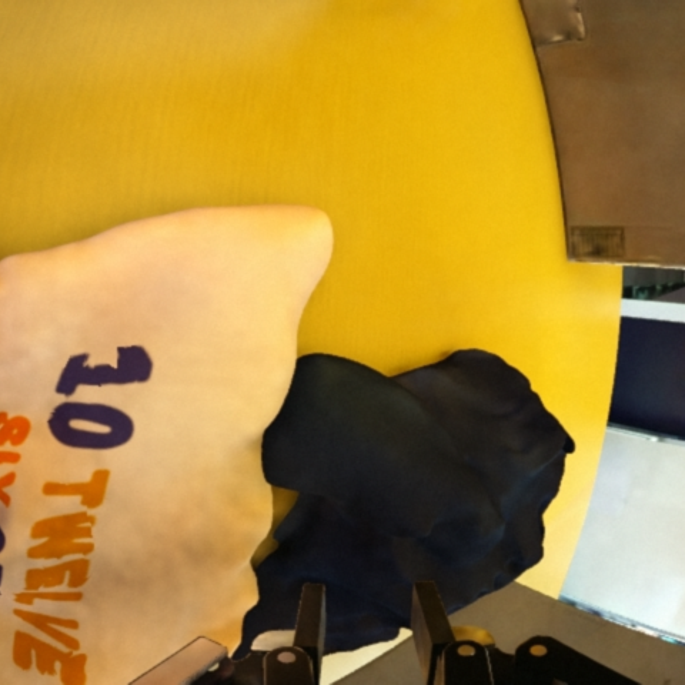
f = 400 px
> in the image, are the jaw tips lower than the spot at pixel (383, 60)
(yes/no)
yes
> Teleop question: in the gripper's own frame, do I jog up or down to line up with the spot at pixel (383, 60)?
up
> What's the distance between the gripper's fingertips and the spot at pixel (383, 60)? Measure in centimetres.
around 33.0 centimetres
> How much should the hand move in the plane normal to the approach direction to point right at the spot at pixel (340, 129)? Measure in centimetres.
1.2 centimetres left, 23.5 centimetres up
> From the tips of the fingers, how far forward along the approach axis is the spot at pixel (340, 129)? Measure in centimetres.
around 10.0 centimetres
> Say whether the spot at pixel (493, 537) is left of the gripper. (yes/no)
no
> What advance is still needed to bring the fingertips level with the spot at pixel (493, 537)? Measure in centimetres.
around 6.5 centimetres
